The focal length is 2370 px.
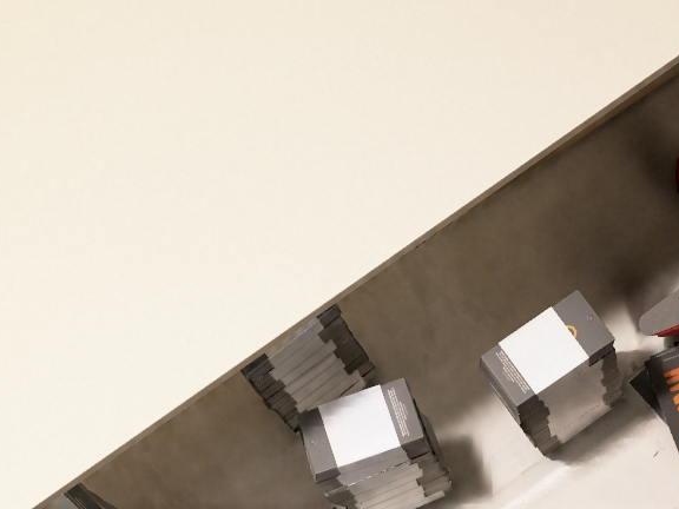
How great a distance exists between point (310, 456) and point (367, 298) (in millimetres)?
306

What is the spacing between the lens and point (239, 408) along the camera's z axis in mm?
2103

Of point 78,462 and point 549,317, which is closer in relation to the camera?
point 78,462

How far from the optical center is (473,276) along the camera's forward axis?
2106 mm

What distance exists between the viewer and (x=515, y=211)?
2.117 metres

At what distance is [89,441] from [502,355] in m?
0.364

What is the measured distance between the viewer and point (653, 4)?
65.69 inches

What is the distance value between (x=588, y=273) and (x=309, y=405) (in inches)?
10.90

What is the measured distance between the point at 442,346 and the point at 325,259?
46.0 cm

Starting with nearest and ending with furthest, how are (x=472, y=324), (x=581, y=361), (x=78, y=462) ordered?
(x=78, y=462) < (x=581, y=361) < (x=472, y=324)

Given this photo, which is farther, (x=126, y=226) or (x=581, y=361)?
(x=581, y=361)

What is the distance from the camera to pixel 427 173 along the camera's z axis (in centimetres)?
165.7

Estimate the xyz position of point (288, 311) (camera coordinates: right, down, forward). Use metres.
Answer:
(-0.036, 0.040, 1.644)

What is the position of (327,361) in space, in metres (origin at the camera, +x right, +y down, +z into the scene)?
(-0.010, 0.088, 1.965)

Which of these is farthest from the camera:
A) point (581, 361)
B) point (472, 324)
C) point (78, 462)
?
point (472, 324)

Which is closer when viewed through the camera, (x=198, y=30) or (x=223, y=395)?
(x=198, y=30)

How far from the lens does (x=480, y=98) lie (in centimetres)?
166.7

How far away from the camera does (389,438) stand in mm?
1830

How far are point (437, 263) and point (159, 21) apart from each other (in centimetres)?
48.6

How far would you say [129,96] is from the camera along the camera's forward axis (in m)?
1.705

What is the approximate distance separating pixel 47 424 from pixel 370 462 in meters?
0.305

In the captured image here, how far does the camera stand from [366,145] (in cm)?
166.9

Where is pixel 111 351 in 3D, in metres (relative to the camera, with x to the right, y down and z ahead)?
(-0.159, 0.068, 1.653)
